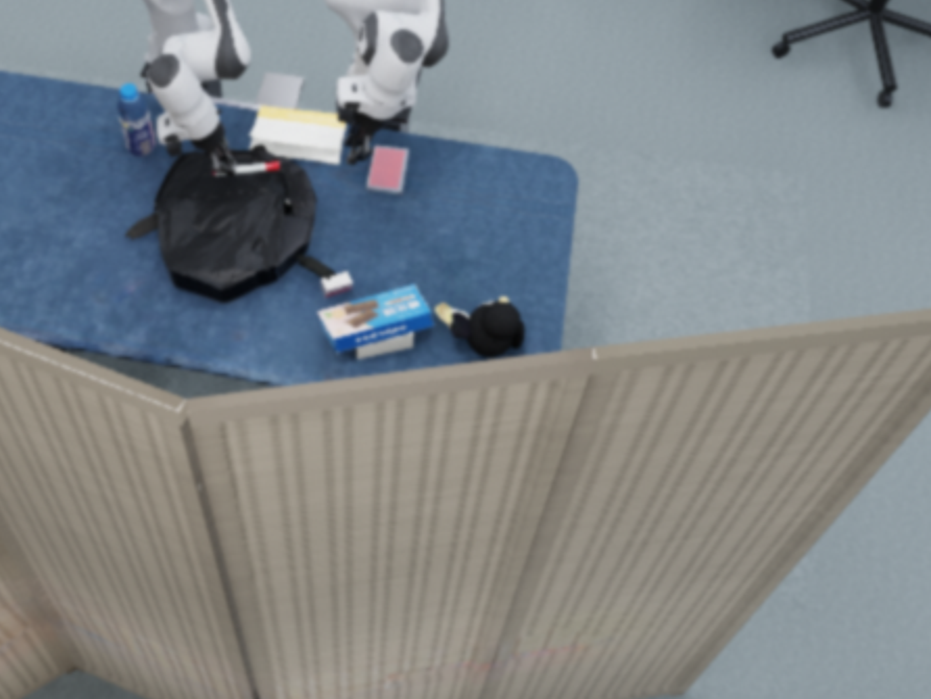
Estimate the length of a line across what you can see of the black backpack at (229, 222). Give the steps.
Physical span ~ 36.2 cm
Endpoints: (158, 240), (316, 201)
Span in pixels = sqrt((316 - 158)**2 + (240 - 201)**2) = 163 px
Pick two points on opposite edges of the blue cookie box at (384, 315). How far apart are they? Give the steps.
Physical span ~ 21.3 cm
Endpoints: (325, 332), (425, 304)
Span in pixels = sqrt((425 - 325)**2 + (332 - 304)**2) = 104 px
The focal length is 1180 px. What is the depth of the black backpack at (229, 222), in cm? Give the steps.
Depth = focal length * physical span / span in pixels = 1180 * 36.2 / 163 = 262.1 cm
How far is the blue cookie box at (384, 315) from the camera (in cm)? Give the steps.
Depth = focal length * physical span / span in pixels = 1180 * 21.3 / 104 = 241.7 cm
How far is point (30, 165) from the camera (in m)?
2.75
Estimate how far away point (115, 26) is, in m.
4.04
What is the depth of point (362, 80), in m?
2.33
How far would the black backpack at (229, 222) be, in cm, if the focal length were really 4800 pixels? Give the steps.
Depth = focal length * physical span / span in pixels = 4800 * 36.2 / 163 = 1066.0 cm
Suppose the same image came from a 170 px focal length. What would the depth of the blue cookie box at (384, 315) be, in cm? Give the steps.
Depth = focal length * physical span / span in pixels = 170 * 21.3 / 104 = 34.8 cm
